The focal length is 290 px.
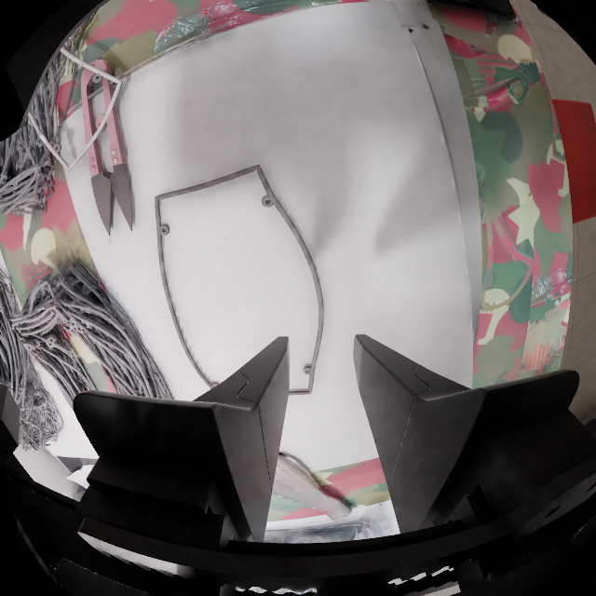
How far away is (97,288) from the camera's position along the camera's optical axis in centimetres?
14.4

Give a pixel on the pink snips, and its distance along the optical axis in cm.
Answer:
(118,164), 12.0 cm

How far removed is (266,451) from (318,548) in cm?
3.3

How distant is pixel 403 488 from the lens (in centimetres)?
6.1

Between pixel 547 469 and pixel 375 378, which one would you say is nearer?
pixel 547 469

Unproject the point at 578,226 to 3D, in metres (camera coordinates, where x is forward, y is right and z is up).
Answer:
(0.824, 1.258, 0.319)

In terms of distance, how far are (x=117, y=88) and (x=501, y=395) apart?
18.9 cm

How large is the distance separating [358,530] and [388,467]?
0.808ft

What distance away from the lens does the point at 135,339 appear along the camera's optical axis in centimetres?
15.7

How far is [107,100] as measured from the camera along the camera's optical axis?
0.345 ft

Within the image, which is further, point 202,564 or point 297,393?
point 297,393

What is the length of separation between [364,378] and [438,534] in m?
0.060

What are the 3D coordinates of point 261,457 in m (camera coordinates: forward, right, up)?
(0.061, -0.009, -0.038)

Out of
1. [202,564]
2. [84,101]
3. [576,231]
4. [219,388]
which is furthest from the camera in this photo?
[576,231]

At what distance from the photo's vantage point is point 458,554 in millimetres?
23

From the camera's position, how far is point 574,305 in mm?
959

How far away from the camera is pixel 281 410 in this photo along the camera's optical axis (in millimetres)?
86

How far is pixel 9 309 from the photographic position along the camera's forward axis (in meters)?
0.149
